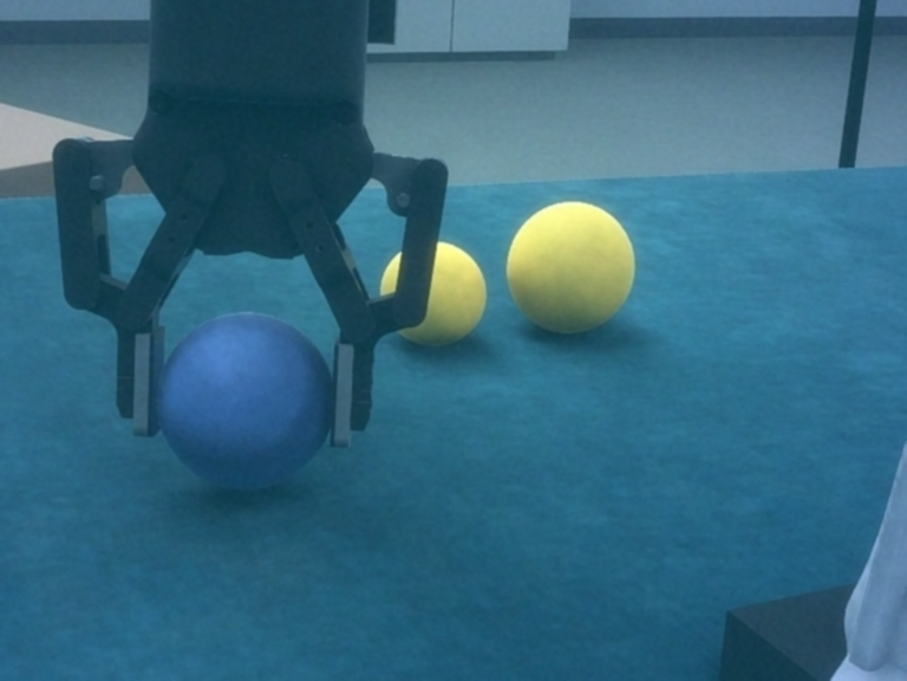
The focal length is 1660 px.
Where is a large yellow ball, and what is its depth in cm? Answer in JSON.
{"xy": [569, 248], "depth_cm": 76.4}
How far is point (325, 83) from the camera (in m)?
0.551
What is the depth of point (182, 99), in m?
0.567
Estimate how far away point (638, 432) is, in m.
0.684
